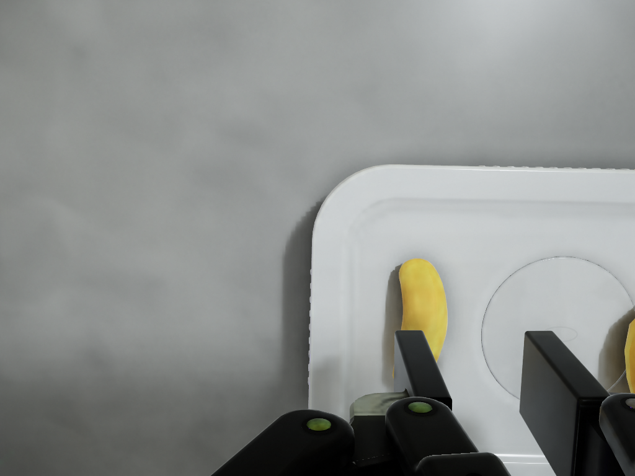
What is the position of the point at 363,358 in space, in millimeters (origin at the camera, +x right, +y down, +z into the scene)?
(15, 39, 224)

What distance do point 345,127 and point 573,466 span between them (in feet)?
0.473

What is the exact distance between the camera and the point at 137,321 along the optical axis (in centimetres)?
25.4

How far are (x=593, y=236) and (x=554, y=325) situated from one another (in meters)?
0.031

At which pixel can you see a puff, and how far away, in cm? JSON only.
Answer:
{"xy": [414, 284], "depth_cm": 20.5}

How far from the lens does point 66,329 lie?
0.254 metres

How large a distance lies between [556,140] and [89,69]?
0.544 feet

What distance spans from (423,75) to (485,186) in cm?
5.2

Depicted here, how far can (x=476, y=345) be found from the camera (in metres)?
0.223

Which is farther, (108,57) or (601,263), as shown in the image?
(108,57)

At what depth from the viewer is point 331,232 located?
216 mm

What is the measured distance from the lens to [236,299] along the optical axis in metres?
0.253

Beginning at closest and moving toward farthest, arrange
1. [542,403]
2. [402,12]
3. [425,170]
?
[542,403]
[425,170]
[402,12]

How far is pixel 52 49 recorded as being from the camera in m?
0.241

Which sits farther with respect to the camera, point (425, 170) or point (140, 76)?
point (140, 76)

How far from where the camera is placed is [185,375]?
0.256m

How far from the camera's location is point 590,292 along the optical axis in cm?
22.1

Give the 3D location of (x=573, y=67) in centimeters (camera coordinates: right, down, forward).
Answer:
(9.0, -6.0, 24.3)
